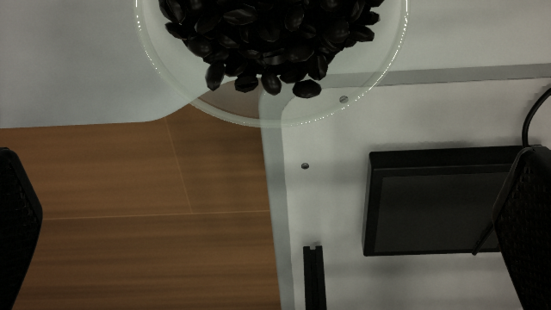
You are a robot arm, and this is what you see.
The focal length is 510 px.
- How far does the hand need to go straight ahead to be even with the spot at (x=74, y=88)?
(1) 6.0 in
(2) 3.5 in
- 1
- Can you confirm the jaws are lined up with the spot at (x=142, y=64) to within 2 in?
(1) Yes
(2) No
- 2
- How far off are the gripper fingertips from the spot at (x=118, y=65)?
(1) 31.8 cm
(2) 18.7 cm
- 2
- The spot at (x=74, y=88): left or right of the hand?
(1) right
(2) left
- 2
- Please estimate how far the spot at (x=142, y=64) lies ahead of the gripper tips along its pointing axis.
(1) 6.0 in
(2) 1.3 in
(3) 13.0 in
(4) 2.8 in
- 1
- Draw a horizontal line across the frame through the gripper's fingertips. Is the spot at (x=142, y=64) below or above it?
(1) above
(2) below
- 1
